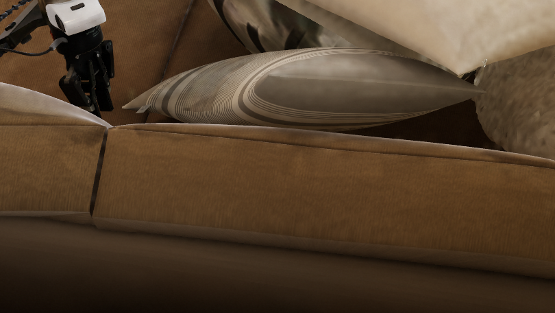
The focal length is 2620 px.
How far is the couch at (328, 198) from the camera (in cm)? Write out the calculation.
Actual size ≈ 16.6 cm
Edges: (322, 251), (336, 132)
Size in the image = sqrt((336 - 322)^2 + (251 - 132)^2) = 120 px
Depth = focal length * actual size / size in the image = 2620 * 16.6 / 120 = 362.4 cm
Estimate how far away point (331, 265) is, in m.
3.62
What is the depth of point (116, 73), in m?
4.24
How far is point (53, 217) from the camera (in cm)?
365.1
